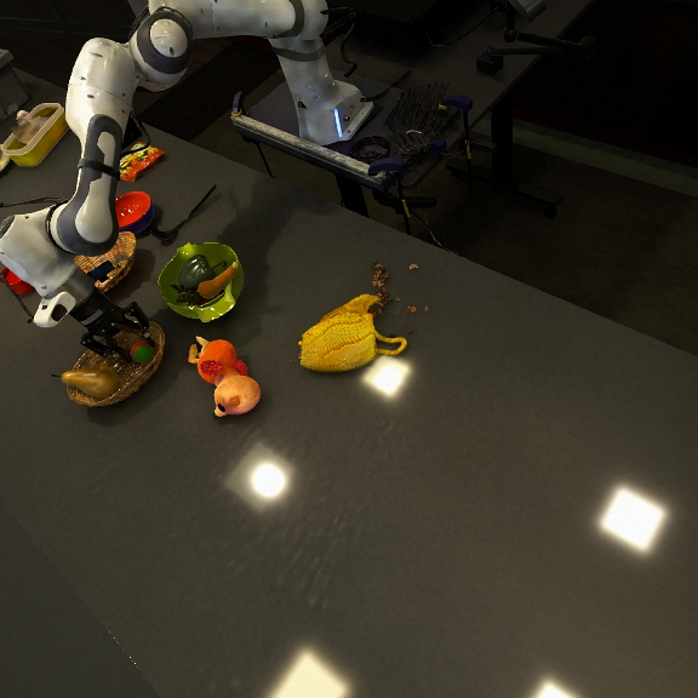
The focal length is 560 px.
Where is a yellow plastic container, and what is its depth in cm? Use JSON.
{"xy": [23, 158], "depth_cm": 174.6}
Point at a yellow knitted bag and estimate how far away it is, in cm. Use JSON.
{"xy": [342, 350], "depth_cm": 108.1}
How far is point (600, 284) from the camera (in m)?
2.227
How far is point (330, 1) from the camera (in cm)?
171.1
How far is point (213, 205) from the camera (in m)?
1.497
